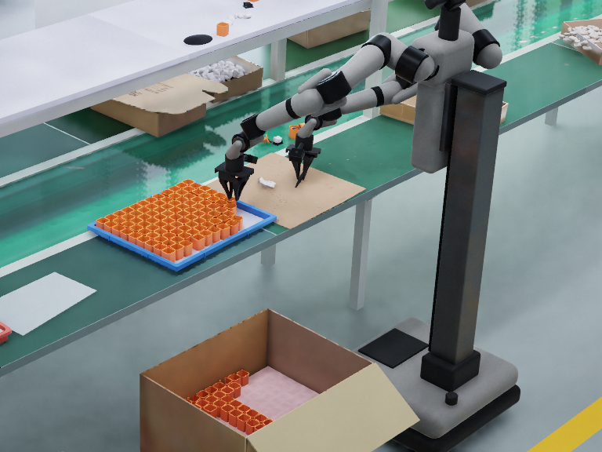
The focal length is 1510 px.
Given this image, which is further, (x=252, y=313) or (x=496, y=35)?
(x=496, y=35)

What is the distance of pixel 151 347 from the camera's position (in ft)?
17.418

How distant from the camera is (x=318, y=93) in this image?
4.205 m

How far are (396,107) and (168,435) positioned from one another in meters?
1.604

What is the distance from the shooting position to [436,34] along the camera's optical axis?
4.443 meters

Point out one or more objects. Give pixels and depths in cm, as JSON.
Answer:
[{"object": "blue tray", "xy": [250, 212], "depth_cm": 455.2}]

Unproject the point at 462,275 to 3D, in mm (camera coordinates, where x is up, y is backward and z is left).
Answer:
(-151, -4633, -496)

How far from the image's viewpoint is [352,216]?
6270 millimetres

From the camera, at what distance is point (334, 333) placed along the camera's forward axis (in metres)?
5.447

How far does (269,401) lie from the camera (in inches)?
174.16

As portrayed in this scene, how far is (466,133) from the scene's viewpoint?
444.0 cm

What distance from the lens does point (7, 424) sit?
486.2 cm

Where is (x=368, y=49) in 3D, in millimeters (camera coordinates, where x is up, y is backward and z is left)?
(504, -4294, -191)

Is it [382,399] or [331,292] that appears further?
[331,292]

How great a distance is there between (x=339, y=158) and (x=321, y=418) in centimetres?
115.0

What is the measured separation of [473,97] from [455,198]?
0.338 metres

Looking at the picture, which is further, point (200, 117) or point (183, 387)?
point (200, 117)

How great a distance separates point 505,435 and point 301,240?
1455 millimetres
